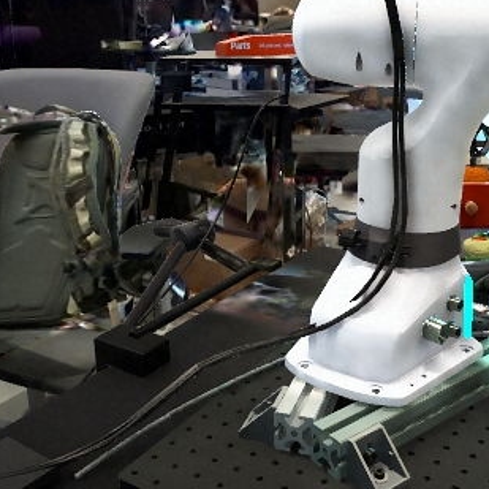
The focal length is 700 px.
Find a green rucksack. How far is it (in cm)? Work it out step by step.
Position in the image: (48, 179)
Edges: (28, 122), (37, 322)
Span in pixels = √((37 − 28)² + (322 − 122)²) = 200 px
Actual span ≈ 45.3 cm
Depth = focal length × actual span ÷ span in pixels = 700 × 45.3 ÷ 200 = 158.5 cm
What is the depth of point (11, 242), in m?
1.56
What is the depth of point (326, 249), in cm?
122.2
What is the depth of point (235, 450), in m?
0.66
